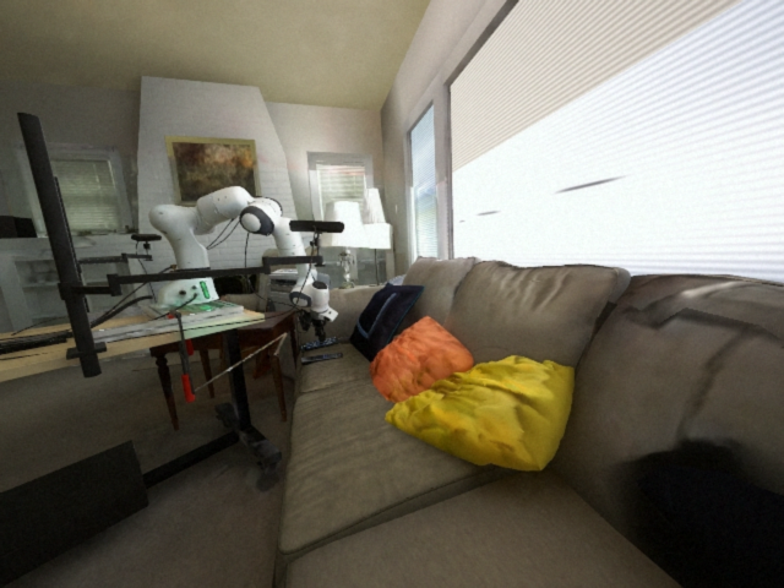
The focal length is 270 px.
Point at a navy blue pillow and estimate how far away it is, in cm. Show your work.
Pixel: (387, 300)
Edge pixels: (360, 351), (403, 285)
Apparent size = sqrt((403 - 360)**2 + (351 - 285)**2) = 79 px
Physical size ~ 37.4 cm
Depth = focal length * physical size / apparent size = 270 * 37.4 / 79 = 127.8 cm
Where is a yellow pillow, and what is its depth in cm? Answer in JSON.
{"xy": [532, 424], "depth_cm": 49.6}
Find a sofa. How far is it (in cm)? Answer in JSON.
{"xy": [388, 466], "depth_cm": 56.7}
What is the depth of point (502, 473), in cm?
56.7
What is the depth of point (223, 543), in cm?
89.7
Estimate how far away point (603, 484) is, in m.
0.464
